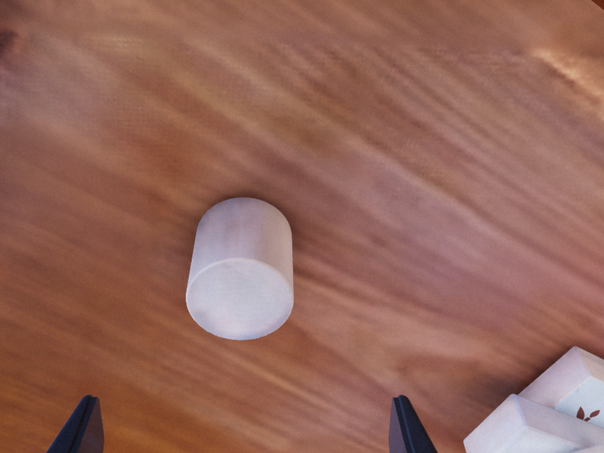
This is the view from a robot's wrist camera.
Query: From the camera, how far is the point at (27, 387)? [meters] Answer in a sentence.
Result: The distance from the camera to the point at (27, 387) is 0.244m.
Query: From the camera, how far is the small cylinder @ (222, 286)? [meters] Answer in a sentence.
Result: The distance from the camera to the small cylinder @ (222, 286) is 0.180m.
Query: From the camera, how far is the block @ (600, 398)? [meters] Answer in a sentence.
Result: The distance from the camera to the block @ (600, 398) is 0.235m.
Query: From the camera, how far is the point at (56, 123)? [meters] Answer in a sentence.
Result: The distance from the camera to the point at (56, 123) is 0.185m.
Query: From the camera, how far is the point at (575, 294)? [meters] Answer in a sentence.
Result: The distance from the camera to the point at (575, 294) is 0.228m.
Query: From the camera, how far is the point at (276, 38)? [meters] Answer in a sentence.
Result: The distance from the camera to the point at (276, 38) is 0.174m.
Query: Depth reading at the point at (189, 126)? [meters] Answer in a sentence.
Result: Along the camera's viewing axis, the point at (189, 126) is 0.187m out.
